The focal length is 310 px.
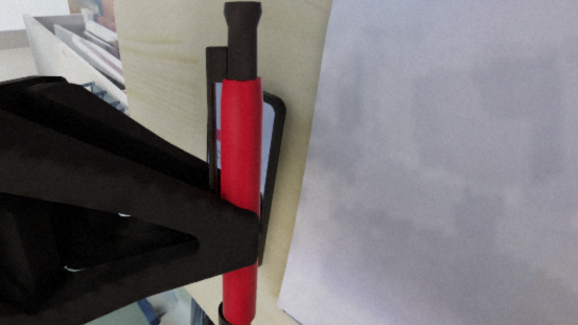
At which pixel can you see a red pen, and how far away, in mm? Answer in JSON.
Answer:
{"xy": [241, 131], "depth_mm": 71}

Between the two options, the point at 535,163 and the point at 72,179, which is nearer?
the point at 72,179

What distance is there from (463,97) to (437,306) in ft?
0.350

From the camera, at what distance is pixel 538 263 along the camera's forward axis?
0.146 m

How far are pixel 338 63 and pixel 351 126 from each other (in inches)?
1.32

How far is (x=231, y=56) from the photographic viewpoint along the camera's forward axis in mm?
66

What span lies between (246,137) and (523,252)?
0.429 ft

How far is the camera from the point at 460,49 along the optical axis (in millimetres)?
133

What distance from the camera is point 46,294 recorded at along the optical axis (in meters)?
0.076

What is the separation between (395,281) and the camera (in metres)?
0.192

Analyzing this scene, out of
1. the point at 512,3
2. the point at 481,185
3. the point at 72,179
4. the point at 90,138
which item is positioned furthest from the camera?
the point at 481,185

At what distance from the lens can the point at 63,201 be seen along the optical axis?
62mm

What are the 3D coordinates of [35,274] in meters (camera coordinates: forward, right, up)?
(0.073, -0.070, -0.030)

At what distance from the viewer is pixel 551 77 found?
0.122 m

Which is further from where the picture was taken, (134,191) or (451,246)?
(451,246)

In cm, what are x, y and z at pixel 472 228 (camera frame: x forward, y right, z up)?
(15.6, 7.3, -2.7)

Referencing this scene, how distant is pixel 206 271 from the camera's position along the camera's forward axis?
0.266 ft

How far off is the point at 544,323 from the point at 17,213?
0.193 m
